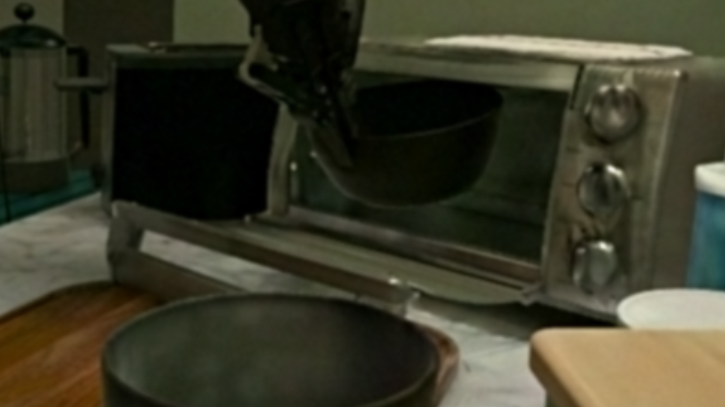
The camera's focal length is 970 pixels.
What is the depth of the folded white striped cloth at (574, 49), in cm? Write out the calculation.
True span ≈ 21.0 cm
Edge pixels: (433, 39), (681, 57)
Apparent span = √((681 − 433)² + (57 − 39)²) = 249 px
Depth = focal length × true span / apparent span = 970 × 21.0 / 249 = 81.8 cm
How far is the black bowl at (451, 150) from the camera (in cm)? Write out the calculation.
True span ≈ 15.0 cm
Edge pixels: (313, 149), (498, 139)
Apparent span = √((498 − 313)² + (149 − 139)²) = 185 px
Depth = focal length × true span / apparent span = 970 × 15.0 / 185 = 78.6 cm
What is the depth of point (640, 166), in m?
0.669
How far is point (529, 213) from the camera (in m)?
0.956
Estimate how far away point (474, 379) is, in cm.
64.6
